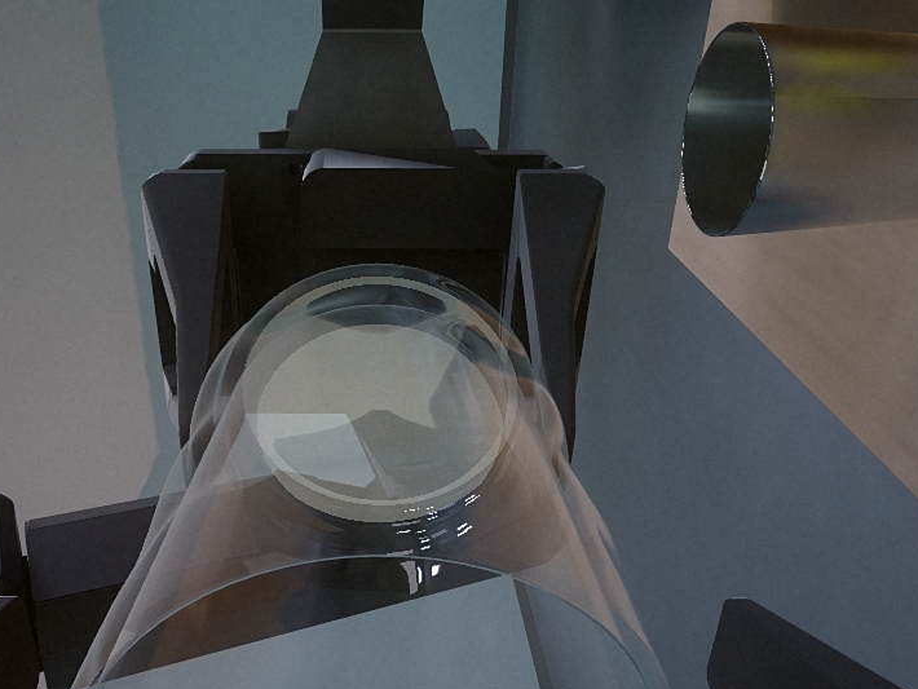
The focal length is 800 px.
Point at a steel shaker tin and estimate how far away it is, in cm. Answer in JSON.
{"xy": [803, 127], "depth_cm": 28.2}
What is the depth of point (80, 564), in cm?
42.4
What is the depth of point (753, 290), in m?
0.638
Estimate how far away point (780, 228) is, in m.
0.315
